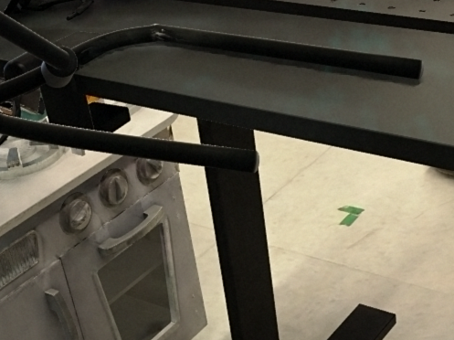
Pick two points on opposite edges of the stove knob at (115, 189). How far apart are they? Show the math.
Actual size: about 4.0 cm
Edge pixels: (112, 203), (119, 175)
Size in pixels = sqrt((119 - 112)^2 + (203 - 175)^2) = 29 px
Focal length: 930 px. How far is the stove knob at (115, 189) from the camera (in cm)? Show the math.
Distance = focal length * actual size / size in pixels = 930 * 4.0 / 29 = 128.3 cm
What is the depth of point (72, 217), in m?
1.224
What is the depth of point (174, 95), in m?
0.630
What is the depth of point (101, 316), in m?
1.330
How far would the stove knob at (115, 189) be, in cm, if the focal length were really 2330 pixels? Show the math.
Distance = focal length * actual size / size in pixels = 2330 * 4.0 / 29 = 321.4 cm
